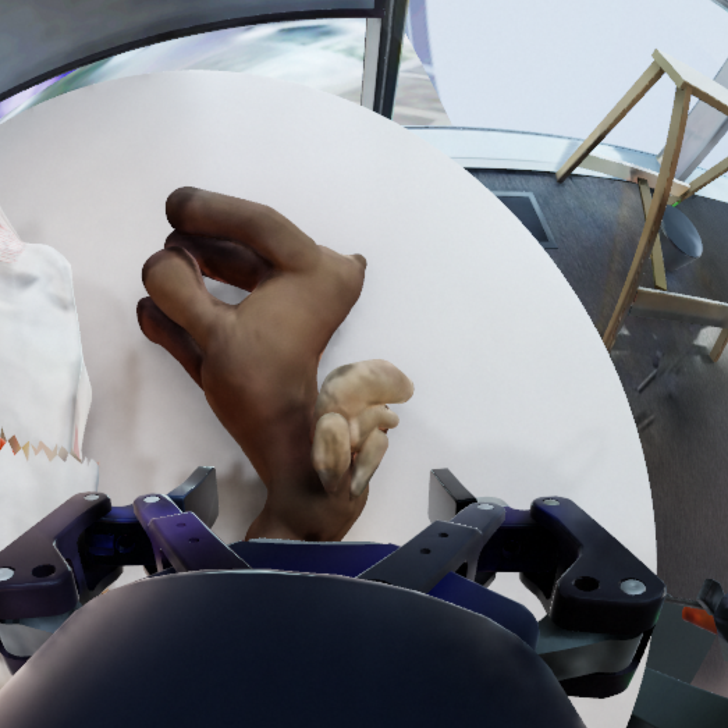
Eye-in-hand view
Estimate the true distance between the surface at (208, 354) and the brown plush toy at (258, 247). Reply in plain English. Straight-line distance, the surface at (208, 354) to the brown plush toy at (258, 247): 5.9 cm.
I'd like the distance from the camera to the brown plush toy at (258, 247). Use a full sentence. The camera sees the brown plush toy at (258, 247) at a depth of 19.1 cm.
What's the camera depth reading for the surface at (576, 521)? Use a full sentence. The surface at (576, 521) sits 9.0 cm from the camera.
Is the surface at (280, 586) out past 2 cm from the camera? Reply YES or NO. YES
